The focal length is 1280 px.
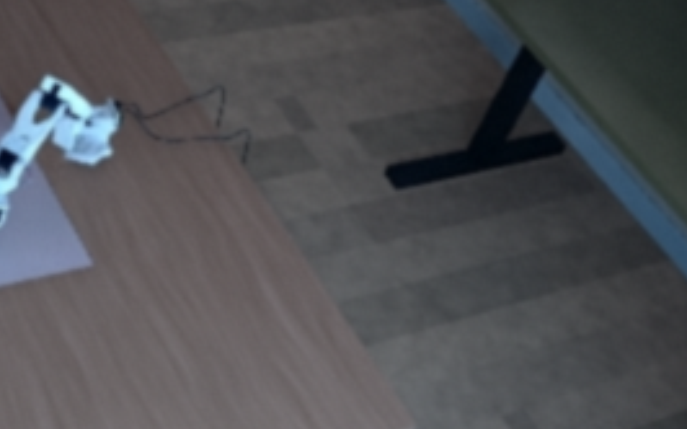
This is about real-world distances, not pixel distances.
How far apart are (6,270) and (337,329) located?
1.912ft

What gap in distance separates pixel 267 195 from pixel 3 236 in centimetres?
145.2

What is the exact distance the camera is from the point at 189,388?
2.059 meters

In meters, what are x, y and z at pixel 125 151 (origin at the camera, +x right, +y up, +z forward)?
(-0.410, 0.120, 2.397)

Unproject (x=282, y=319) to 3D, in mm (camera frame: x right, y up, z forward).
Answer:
(-105, -182, 2230)

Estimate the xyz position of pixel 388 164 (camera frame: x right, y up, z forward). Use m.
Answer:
(0.129, 0.146, 3.810)

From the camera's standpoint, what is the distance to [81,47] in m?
2.565

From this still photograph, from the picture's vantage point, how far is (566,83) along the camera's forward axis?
306.0cm

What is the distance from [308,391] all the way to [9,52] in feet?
3.036

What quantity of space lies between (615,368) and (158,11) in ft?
5.652

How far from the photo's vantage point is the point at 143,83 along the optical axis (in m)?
2.547

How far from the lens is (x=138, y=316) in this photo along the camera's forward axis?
2.129 m

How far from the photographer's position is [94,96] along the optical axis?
2.475m

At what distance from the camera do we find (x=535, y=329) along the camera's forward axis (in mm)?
3521

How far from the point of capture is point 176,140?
2.425 m

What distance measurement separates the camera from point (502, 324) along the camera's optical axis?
3.493m

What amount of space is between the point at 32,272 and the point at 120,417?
315 mm
